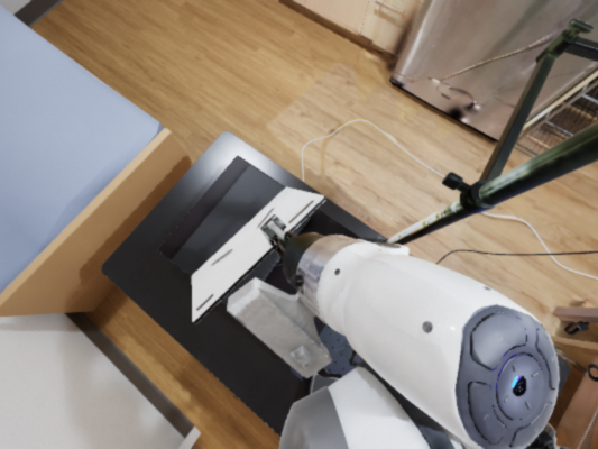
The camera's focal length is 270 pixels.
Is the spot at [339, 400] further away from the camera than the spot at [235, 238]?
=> no
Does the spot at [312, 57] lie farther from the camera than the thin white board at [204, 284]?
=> yes
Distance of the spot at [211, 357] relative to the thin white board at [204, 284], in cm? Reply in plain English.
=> The real-world distance between the thin white board at [204, 284] and the spot at [211, 357] is approximately 34.9 centimetres.
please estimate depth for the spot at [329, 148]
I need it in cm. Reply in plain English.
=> From the lens, the spot at [329, 148] is about 175.0 centimetres away.
